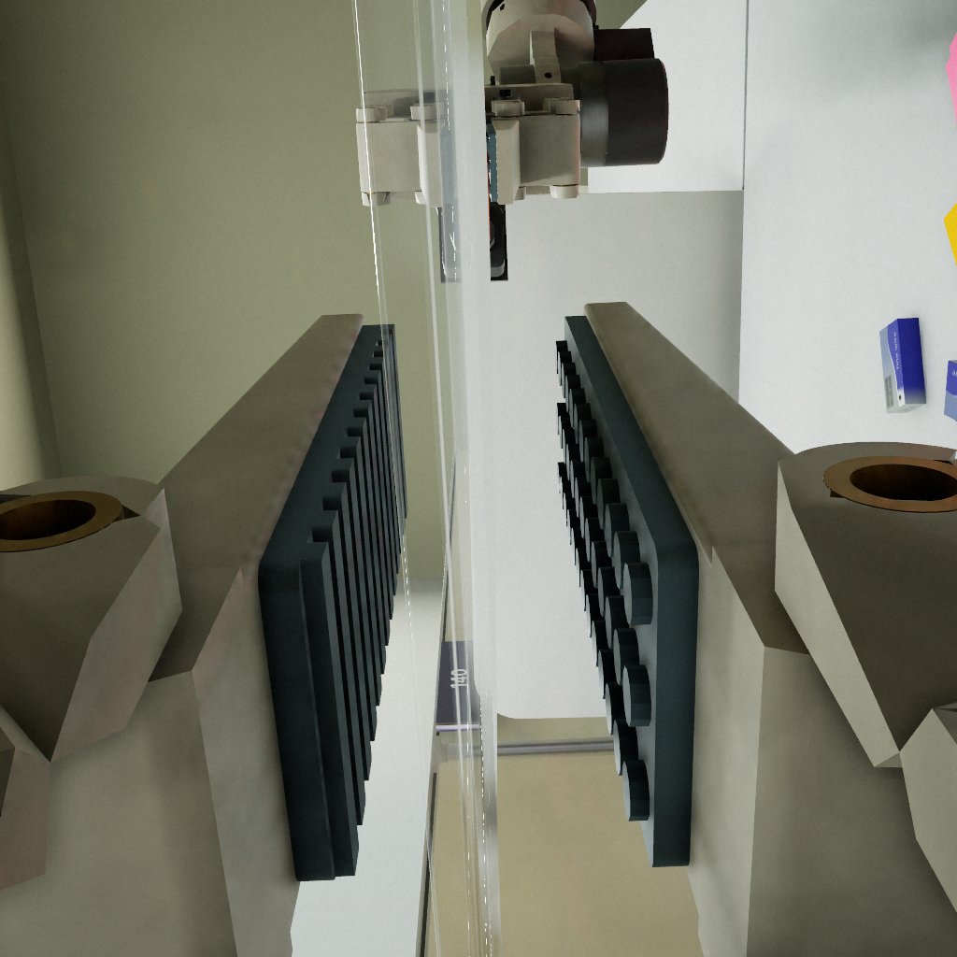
pixel x=516, y=90 separation from fingertips	33.3 cm
